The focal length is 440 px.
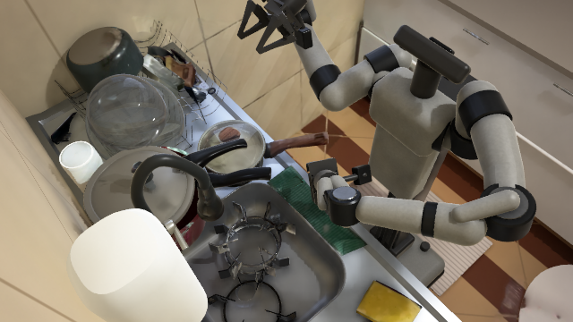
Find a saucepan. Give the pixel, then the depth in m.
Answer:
(276,150), 1.191 m

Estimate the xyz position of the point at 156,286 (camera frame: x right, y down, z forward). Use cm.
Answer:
(-13.8, 13.3, 47.0)

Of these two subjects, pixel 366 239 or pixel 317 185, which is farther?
pixel 366 239

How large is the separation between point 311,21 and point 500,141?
624 millimetres

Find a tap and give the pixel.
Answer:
(214,205)

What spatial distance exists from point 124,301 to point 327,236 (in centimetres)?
73.7

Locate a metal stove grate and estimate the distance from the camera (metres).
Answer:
[220,250], 1.166 metres

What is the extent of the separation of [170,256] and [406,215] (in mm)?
462

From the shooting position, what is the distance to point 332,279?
1176 millimetres

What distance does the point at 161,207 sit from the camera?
100.7 centimetres

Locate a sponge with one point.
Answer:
(384, 310)

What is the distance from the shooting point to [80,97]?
143.6 cm

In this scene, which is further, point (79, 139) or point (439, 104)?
point (79, 139)

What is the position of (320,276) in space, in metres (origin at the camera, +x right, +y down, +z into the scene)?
(0.093, 0.312, 1.191)

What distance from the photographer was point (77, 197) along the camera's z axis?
1.22m

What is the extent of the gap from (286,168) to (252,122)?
0.20 metres

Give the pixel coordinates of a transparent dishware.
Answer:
(131, 119)

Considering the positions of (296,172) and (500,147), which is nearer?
(500,147)

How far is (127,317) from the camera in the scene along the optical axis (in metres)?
0.47

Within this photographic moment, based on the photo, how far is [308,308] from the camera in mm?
1147

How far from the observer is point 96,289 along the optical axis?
448 mm

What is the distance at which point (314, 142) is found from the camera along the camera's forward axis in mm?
1172
